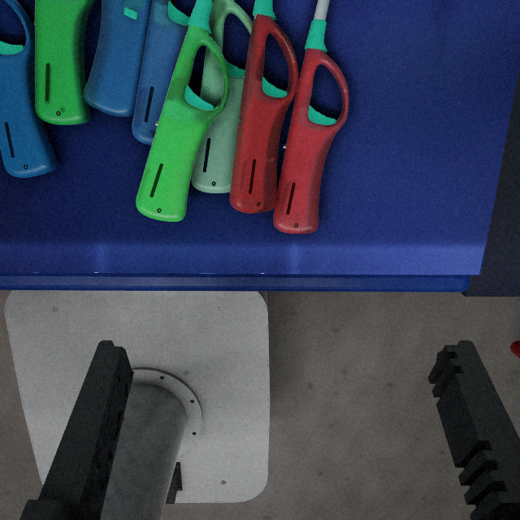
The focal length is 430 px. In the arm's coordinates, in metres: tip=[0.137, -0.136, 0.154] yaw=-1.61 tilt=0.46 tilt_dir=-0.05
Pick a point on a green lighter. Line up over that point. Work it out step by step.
Green lighter: pixel (175, 161)
Spot straight below the gripper: (266, 195)
Offset right in the picture ≈ -0.068 m
Offset up in the picture ≈ 0.027 m
Picture right, in the arm's axes = (cos(yaw), sin(yaw)) = (cos(-1.61), sin(-1.61)) = (-0.039, -0.999)
Picture up, in the arm's axes = (-sin(yaw), cos(yaw)) = (0.999, -0.039)
Move = offset right · picture right + offset up · picture up = -0.068 · (-0.039, -0.999) + 0.027 · (0.999, -0.039) = (0.030, 0.067) m
Goal = tip + move = (0.137, -0.136) + (0.030, 0.067) = (0.167, -0.069) m
Length of the move = √(0.030² + 0.067²) = 0.073 m
Lined up already (within 0.02 m)? 0.073 ≥ 0.02, so no
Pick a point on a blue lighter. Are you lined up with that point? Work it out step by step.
Blue lighter: pixel (115, 41)
Spot straight below the gripper: (266, 195)
Offset right in the picture ≈ -0.109 m
Offset up in the picture ≈ 0.111 m
Picture right, in the arm's axes = (cos(yaw), sin(yaw)) = (cos(-1.61), sin(-1.61)) = (-0.039, -0.999)
Picture up, in the arm's axes = (-sin(yaw), cos(yaw)) = (0.999, -0.039)
Move = offset right · picture right + offset up · picture up = -0.109 · (-0.039, -0.999) + 0.111 · (0.999, -0.039) = (0.115, 0.105) m
Goal = tip + move = (0.137, -0.136) + (0.115, 0.105) = (0.252, -0.031) m
Length of the move = √(0.115² + 0.105²) = 0.156 m
Lined up (within 0.02 m)? 0.156 ≥ 0.02, so no
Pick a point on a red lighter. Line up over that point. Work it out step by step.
Red lighter: pixel (297, 188)
Spot straight below the gripper: (266, 195)
Offset right in the picture ≈ 0.026 m
Offset up in the picture ≈ 0.005 m
Picture right, in the arm's axes = (cos(yaw), sin(yaw)) = (cos(-1.61), sin(-1.61)) = (-0.039, -0.999)
Picture up, in the arm's axes = (-sin(yaw), cos(yaw)) = (0.999, -0.039)
Move = offset right · picture right + offset up · picture up = 0.026 · (-0.039, -0.999) + 0.005 · (0.999, -0.039) = (0.004, -0.026) m
Goal = tip + move = (0.137, -0.136) + (0.004, -0.026) = (0.141, -0.162) m
Length of the move = √(0.004² + (-0.026)²) = 0.026 m
Lined up already (within 0.02 m)? 0.026 ≥ 0.02, so no
